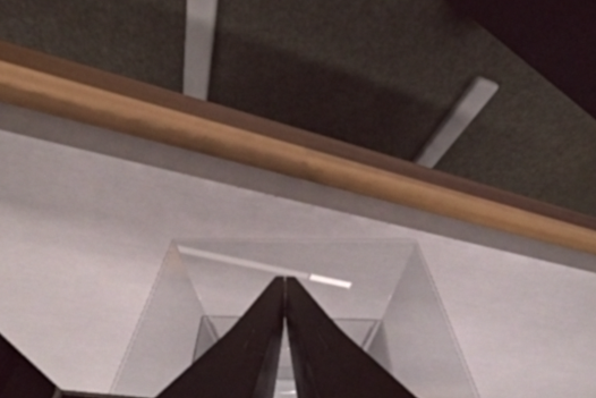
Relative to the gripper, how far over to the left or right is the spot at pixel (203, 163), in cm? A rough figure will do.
4 cm left or so.
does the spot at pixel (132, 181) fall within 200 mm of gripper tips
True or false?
true
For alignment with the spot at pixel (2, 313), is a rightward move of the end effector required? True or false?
false
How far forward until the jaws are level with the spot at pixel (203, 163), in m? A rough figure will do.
0.06 m in the pointing direction.
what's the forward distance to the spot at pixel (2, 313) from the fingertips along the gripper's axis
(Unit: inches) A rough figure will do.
4 in forward.
